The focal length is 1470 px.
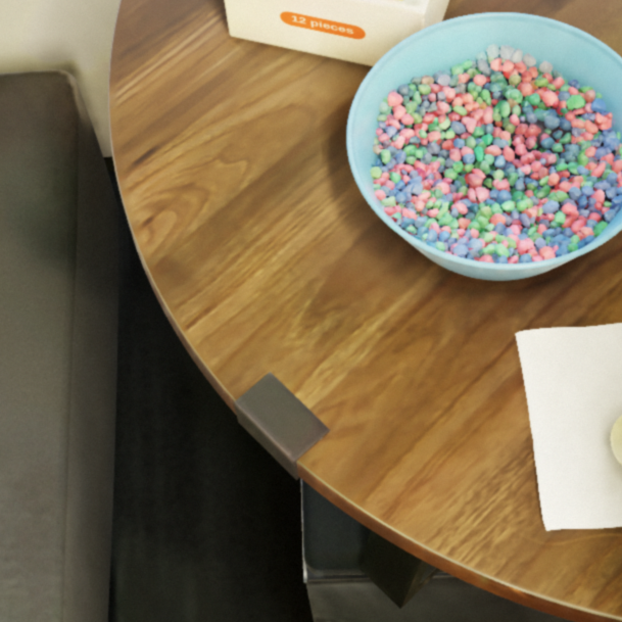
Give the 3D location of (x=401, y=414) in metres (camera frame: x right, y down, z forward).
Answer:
(0.051, 0.058, 0.823)

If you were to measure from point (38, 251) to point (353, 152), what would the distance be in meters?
0.881

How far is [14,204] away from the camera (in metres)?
1.677

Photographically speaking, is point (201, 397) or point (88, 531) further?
point (201, 397)

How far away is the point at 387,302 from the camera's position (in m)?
0.858

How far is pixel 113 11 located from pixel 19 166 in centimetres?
26.6

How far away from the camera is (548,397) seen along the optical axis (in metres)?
0.822

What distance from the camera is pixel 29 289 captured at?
162.5 centimetres

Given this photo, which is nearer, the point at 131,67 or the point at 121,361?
the point at 131,67

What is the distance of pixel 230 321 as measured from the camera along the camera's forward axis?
857 millimetres

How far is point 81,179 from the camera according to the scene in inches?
68.34

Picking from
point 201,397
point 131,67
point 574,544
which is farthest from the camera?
point 201,397

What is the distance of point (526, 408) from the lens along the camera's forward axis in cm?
82.1

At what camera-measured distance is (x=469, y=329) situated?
0.847 m

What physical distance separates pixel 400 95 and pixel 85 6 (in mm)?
1038

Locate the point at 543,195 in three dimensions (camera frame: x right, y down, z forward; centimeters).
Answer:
(13.3, -6.6, 84.2)

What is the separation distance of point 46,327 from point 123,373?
0.399 m

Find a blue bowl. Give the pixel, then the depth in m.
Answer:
[517, 29], 0.875 m
